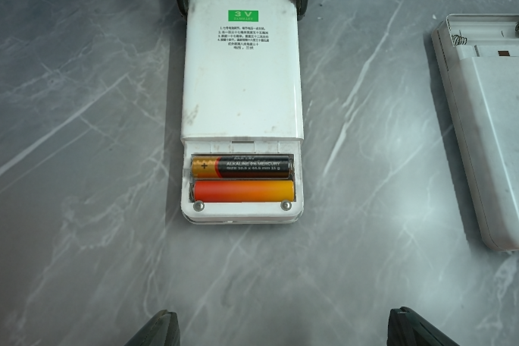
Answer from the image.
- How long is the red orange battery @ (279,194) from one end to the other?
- About 43 millimetres
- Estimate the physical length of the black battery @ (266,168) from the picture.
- About 43 millimetres
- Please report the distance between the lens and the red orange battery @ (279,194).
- About 128 millimetres
